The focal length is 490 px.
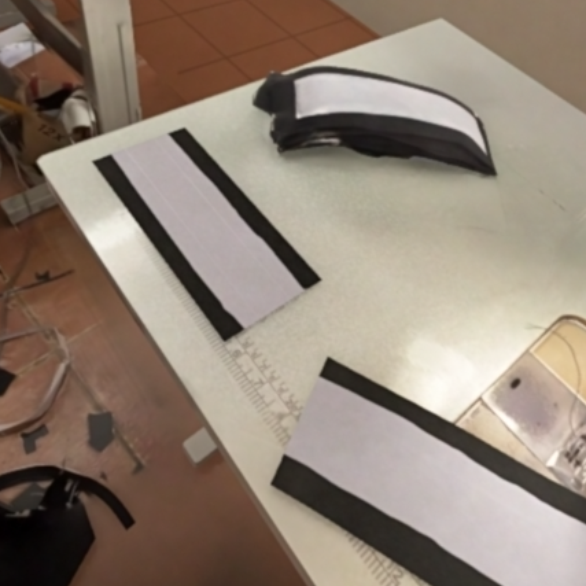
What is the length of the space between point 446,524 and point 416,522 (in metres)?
0.019

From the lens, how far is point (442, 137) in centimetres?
44.9

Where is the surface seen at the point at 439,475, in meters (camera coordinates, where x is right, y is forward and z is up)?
(0.093, 0.330, -0.107)

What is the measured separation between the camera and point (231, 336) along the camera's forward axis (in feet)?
1.154

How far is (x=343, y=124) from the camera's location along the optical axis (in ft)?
1.415

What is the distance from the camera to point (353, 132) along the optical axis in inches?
17.33

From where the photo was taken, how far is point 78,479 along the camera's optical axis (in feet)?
3.153

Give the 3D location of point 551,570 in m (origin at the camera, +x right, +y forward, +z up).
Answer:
(0.151, 0.315, -0.153)

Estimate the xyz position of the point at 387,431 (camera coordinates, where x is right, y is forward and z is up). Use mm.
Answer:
(62, 338, -82)

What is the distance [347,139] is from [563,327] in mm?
245

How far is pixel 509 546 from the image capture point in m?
0.317

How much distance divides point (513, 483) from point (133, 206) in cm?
33.8

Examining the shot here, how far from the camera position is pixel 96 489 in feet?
3.142

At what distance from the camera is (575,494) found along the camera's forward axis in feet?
1.111

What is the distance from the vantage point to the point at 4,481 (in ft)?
3.118
